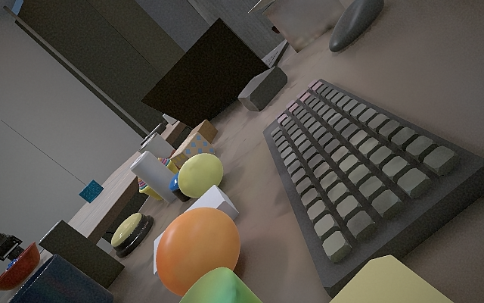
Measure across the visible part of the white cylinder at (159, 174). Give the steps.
Physical span ~ 4.5 cm
Opposite edges: (149, 187), (166, 167)
Apparent span = sqrt((166 - 149)**2 + (187 - 167)**2) = 26 px
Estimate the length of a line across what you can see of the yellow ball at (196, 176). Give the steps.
Physical span ~ 6.9 cm
Opposite edges: (179, 188), (220, 161)
Apparent span = sqrt((220 - 179)**2 + (188 - 161)**2) = 49 px
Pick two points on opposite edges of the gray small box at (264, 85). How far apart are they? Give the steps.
Physical span ~ 10.4 cm
Opposite edges: (245, 107), (280, 68)
Apparent span = sqrt((280 - 245)**2 + (107 - 68)**2) = 52 px
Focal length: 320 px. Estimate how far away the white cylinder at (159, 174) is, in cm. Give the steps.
Depth = focal length * physical span / apparent span = 320 * 4.5 / 26 = 55.4 cm
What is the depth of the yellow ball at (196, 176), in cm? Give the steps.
Depth = focal length * physical span / apparent span = 320 * 6.9 / 49 = 45.1 cm
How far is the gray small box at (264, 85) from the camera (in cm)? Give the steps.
Depth = focal length * physical span / apparent span = 320 * 10.4 / 52 = 64.0 cm
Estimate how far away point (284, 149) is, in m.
0.339
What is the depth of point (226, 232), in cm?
25.9
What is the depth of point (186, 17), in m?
2.191
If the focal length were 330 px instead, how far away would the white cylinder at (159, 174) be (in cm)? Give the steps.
Depth = focal length * physical span / apparent span = 330 * 4.5 / 26 = 57.1 cm
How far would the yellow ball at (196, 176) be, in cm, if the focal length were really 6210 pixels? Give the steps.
Depth = focal length * physical span / apparent span = 6210 * 6.9 / 49 = 874.5 cm
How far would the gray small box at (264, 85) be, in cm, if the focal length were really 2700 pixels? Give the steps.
Depth = focal length * physical span / apparent span = 2700 * 10.4 / 52 = 540.0 cm
